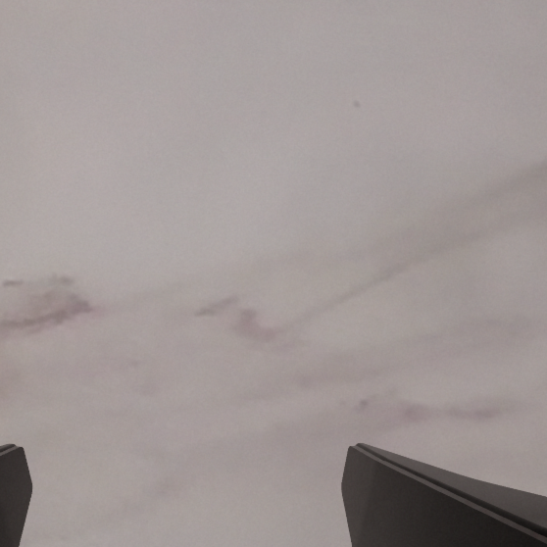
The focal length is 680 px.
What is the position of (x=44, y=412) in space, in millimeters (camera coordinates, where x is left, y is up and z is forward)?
(117, -71, 334)

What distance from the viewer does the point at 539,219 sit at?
1.269 feet

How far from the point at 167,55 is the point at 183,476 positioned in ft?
0.78

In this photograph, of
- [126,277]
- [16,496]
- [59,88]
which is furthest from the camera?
[59,88]

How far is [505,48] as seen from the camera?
0.42 m

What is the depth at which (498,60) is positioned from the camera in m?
0.41

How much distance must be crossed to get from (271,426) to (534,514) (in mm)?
287

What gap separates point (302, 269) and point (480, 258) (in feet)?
0.31

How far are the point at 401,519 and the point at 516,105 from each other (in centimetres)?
36.3

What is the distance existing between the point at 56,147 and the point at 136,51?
0.07m

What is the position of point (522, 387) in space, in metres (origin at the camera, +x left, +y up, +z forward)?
(-0.126, -0.059, 0.359)

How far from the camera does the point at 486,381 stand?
1.176ft

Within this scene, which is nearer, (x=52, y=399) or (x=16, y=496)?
(x=16, y=496)

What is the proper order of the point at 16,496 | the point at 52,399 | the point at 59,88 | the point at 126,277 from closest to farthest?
the point at 16,496
the point at 52,399
the point at 126,277
the point at 59,88

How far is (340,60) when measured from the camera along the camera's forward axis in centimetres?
40.5

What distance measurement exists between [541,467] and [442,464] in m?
0.05

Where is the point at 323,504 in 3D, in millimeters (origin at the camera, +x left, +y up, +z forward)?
(-24, -114, 334)

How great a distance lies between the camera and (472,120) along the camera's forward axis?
1.315 feet

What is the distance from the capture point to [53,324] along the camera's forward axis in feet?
1.14

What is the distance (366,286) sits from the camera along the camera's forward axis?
1.206 feet

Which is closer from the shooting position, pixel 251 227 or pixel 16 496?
pixel 16 496

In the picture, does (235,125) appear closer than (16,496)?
No

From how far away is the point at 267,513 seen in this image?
0.33 meters
